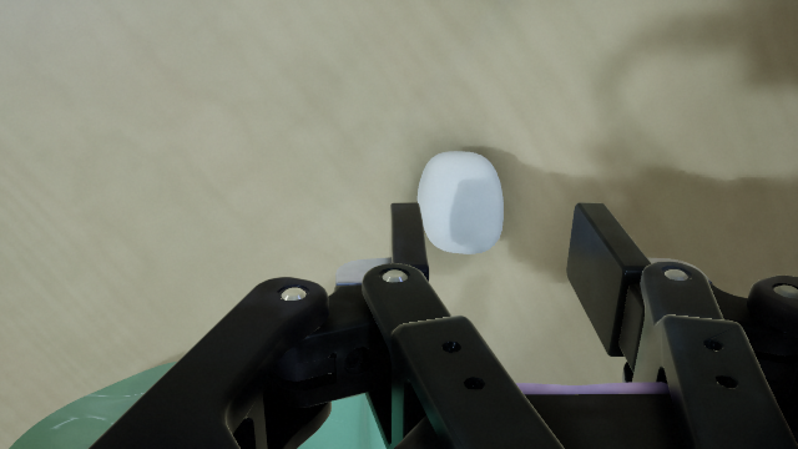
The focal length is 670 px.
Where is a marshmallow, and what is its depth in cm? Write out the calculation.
Pixel: (470, 190)
Edges: (460, 151), (460, 253)
Size in pixels = 253 - 151 = 102 px
True size ~ 3.1 cm
Distance from the camera = focal length * true size / size in pixels = 670 * 3.1 / 102 = 20.4 cm
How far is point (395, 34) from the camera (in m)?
0.203
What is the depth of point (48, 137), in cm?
21.3
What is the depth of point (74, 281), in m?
0.234
